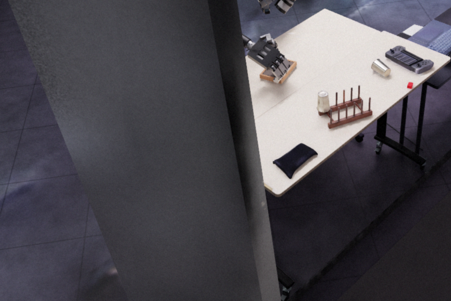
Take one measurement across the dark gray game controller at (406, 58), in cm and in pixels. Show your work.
Physical span ≈ 21.9 cm
Edge pixels: (390, 50), (429, 69)
Span in the image = √((429 − 390)² + (69 − 50)²) = 43 px
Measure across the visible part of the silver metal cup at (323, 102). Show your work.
Physical span ≈ 9.9 cm
Edge pixels: (323, 90), (323, 112)
Span in the image = 112 − 90 = 22 px
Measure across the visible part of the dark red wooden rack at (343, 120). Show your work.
Physical span ≈ 24.3 cm
Edge pixels: (319, 115), (370, 98)
Span in the image = √((370 − 319)² + (115 − 98)²) = 54 px
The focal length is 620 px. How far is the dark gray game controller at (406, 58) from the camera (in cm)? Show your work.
Distance from the camera = focal length × physical span / span in the image = 620 × 21.9 / 43 = 315.8 cm
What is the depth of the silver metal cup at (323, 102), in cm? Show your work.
Distance from the camera = focal length × physical span / span in the image = 620 × 9.9 / 22 = 279.0 cm
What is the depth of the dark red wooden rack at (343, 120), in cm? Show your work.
Distance from the camera = focal length × physical span / span in the image = 620 × 24.3 / 54 = 279.0 cm
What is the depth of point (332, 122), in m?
2.719
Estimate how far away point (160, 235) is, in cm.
246.1
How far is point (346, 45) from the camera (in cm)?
322.9
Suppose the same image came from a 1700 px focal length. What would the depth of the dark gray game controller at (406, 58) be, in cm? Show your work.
Distance from the camera = focal length × physical span / span in the image = 1700 × 21.9 / 43 = 865.8 cm
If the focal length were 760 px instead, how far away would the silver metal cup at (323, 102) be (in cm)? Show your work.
Distance from the camera = focal length × physical span / span in the image = 760 × 9.9 / 22 = 342.0 cm
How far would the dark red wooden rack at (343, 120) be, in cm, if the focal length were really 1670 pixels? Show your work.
Distance from the camera = focal length × physical span / span in the image = 1670 × 24.3 / 54 = 751.5 cm
